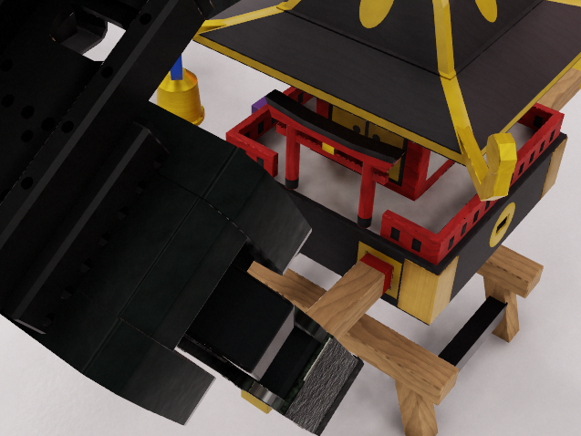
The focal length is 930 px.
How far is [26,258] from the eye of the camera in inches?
6.63

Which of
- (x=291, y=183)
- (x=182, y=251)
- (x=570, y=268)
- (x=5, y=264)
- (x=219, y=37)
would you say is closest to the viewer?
(x=5, y=264)

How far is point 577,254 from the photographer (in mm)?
549

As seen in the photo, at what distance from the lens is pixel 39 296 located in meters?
0.171

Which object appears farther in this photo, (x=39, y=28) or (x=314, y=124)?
(x=314, y=124)

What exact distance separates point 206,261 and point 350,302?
0.182 m

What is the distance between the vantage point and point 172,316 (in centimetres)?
18.8

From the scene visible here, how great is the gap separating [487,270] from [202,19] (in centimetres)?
32.5

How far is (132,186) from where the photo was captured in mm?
180

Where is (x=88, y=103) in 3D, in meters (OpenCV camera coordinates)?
(-0.037, -0.021, 0.167)

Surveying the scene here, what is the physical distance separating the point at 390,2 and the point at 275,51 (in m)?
0.047

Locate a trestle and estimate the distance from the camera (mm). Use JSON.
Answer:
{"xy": [365, 338], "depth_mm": 432}

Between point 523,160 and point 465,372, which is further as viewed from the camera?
point 465,372

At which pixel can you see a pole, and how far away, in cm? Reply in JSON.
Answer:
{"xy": [338, 298], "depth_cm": 36.6}

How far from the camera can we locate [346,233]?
0.388 meters

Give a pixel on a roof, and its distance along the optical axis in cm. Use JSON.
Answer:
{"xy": [420, 24], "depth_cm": 34.0}

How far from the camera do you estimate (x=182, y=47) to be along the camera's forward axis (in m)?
0.178

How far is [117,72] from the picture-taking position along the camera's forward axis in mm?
167

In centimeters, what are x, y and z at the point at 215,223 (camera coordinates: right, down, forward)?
(-1.5, 0.1, 18.8)

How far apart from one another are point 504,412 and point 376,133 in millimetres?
169
